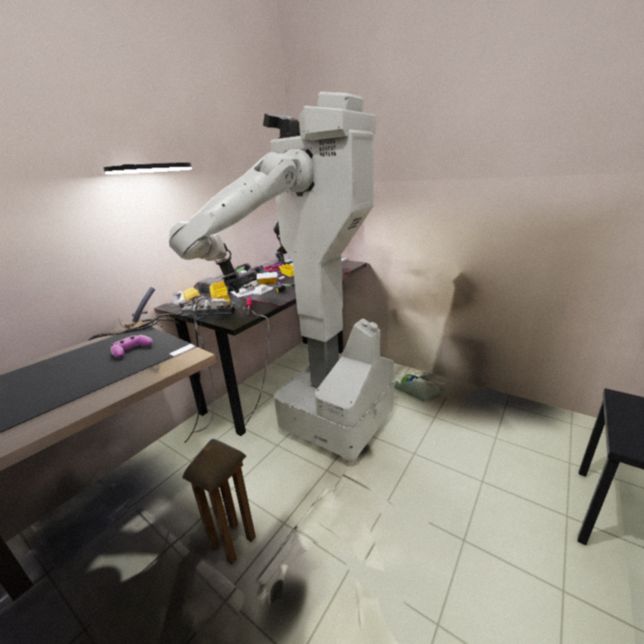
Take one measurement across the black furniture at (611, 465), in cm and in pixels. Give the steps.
True span ≈ 53.3 cm
Endpoints: (591, 532), (634, 395)
Apparent span = √((634 - 591)² + (532 - 395)²) = 144 px
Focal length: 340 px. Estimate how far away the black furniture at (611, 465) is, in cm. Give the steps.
Distance = focal length · true span / apparent span = 340 · 53.3 / 144 = 125.8 cm
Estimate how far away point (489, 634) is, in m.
1.04
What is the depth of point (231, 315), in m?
1.58
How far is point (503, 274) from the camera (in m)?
1.86
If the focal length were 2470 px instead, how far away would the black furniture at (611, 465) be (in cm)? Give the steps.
Distance = focal length · true span / apparent span = 2470 · 53.3 / 144 = 914.2 cm
